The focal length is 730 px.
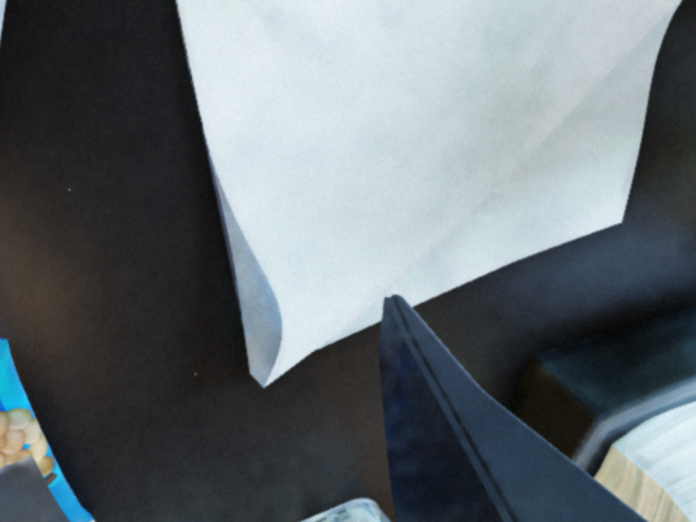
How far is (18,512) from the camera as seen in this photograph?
0.237 meters

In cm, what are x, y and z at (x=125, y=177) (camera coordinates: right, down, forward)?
(-6.5, -2.4, 20.2)

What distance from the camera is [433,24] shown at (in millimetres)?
221

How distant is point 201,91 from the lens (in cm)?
19.7

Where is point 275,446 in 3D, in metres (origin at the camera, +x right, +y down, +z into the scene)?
(-0.033, 0.078, 0.310)

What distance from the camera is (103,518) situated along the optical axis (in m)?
0.284

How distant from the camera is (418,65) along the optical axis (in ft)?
0.737

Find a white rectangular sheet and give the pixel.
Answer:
(422,144)

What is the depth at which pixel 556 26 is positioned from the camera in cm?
23.7

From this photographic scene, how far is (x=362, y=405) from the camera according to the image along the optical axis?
0.323 meters

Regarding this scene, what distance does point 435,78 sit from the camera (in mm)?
229
